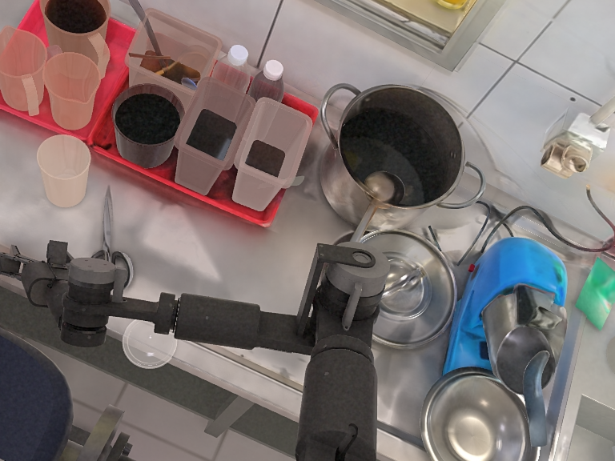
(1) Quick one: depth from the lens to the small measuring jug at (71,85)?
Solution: 144 cm
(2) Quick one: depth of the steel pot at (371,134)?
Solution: 148 cm
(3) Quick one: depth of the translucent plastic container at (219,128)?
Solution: 143 cm
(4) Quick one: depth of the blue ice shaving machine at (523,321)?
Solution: 130 cm
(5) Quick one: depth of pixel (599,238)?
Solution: 166 cm
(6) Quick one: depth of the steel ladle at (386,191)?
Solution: 136 cm
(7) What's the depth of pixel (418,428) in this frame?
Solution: 141 cm
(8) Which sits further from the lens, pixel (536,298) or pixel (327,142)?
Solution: pixel (327,142)
